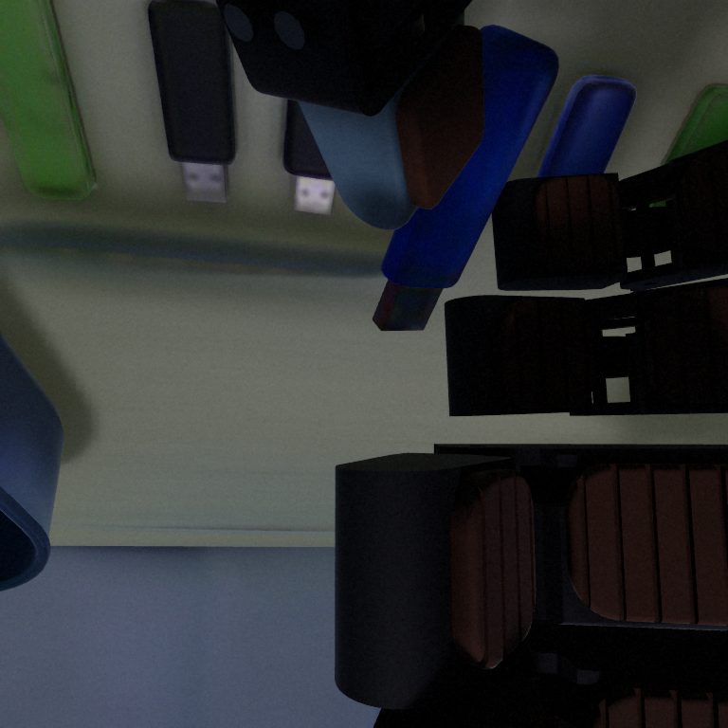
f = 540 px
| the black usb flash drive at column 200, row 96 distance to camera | 5.7 inches |
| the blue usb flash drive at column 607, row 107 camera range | 6.0 inches |
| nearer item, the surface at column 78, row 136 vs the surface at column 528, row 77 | The surface at column 528, row 77 |
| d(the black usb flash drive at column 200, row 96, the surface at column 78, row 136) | 1.5 inches |
